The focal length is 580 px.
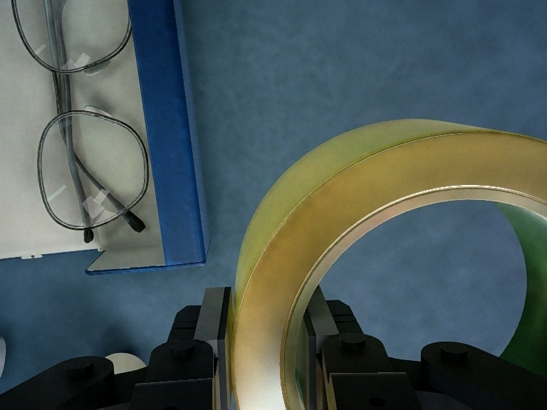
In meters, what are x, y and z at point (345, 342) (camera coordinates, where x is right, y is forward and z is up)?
(0.014, 0.112, -0.027)

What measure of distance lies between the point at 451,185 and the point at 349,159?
23 millimetres

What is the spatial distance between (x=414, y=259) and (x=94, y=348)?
16.9 cm

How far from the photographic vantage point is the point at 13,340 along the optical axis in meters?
0.292

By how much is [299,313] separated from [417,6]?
0.189 m

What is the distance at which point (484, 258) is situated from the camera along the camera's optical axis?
0.294 metres

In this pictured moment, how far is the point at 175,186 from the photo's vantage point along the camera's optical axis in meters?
0.242

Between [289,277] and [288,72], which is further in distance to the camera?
[288,72]

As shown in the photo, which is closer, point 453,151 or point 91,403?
point 91,403

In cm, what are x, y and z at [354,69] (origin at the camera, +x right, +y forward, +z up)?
(3.8, 27.1, 6.4)

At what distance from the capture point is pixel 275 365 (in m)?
0.132

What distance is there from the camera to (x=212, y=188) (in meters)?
0.280

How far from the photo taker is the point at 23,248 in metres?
0.280

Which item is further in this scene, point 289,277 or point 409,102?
point 409,102

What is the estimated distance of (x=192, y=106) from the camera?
26.3cm

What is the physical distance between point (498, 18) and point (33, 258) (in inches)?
9.84

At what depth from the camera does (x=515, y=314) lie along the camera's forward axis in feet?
0.990
